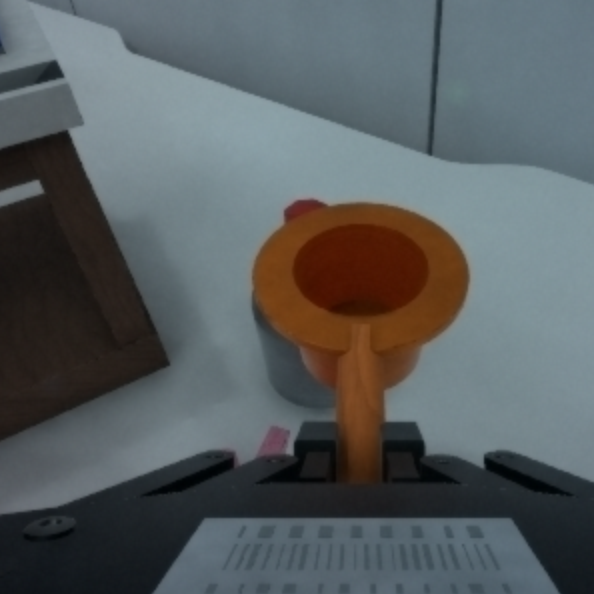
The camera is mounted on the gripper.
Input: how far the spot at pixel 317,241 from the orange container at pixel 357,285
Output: 22 mm
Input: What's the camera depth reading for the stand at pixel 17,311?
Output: 284 mm
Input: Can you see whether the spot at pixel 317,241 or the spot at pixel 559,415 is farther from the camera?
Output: the spot at pixel 559,415
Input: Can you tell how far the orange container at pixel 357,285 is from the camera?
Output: 174 mm
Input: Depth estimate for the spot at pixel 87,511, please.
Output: 69 mm
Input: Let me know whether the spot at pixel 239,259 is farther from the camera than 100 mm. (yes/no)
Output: yes
